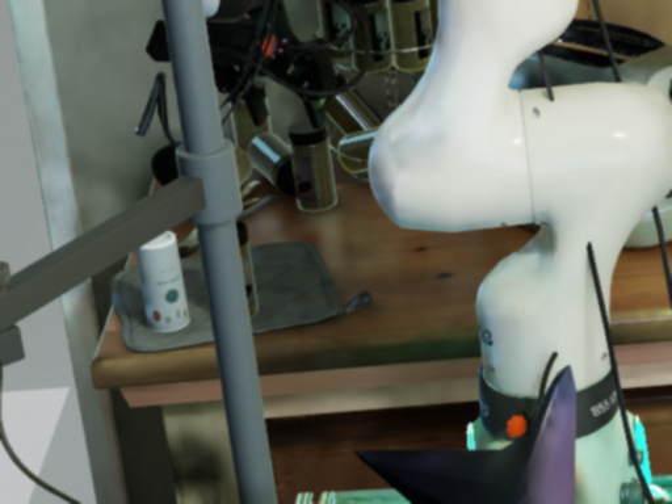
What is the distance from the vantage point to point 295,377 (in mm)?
2398

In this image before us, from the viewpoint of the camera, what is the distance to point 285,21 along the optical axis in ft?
8.215

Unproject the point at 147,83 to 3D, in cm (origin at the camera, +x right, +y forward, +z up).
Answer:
(-21.5, 282.6, 19.2)

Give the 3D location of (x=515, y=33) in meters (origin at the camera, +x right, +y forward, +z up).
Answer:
(0.141, 1.954, 0.172)

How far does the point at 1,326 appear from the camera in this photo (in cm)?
169.3

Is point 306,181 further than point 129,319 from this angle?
Yes

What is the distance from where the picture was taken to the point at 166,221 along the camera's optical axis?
1.820m

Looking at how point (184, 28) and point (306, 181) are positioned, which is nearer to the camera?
point (184, 28)

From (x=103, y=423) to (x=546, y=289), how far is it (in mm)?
1070

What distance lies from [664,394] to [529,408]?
38.0 cm

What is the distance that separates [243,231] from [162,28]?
0.233 meters

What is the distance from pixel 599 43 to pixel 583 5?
0.289 ft

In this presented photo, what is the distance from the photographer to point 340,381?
2.400 meters

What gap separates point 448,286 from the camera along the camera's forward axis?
244.9 centimetres

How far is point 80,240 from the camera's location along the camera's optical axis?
1.762 m

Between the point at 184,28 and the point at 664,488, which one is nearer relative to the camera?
the point at 184,28

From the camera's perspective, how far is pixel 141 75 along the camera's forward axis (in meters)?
2.822
